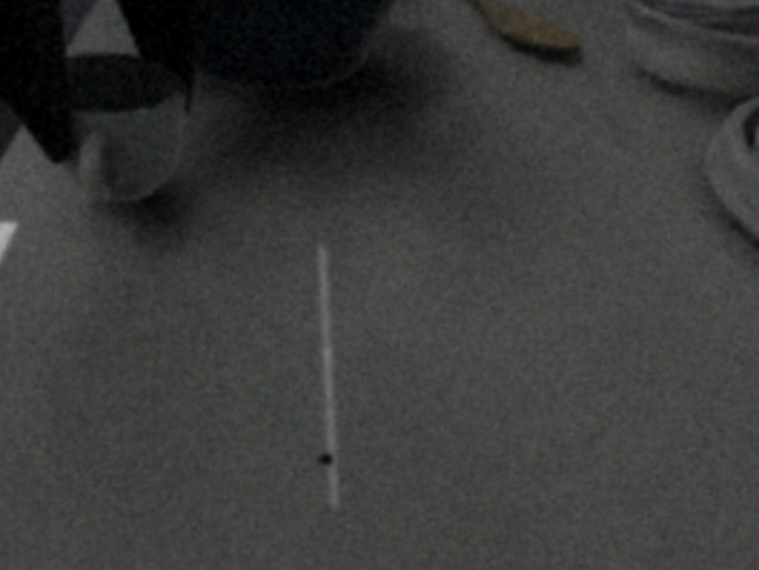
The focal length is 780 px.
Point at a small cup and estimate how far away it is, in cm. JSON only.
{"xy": [118, 101], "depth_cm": 35.4}
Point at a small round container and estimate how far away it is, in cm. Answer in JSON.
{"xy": [720, 4], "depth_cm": 60.9}
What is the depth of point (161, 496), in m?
0.230
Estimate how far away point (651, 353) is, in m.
0.316
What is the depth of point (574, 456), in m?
0.266
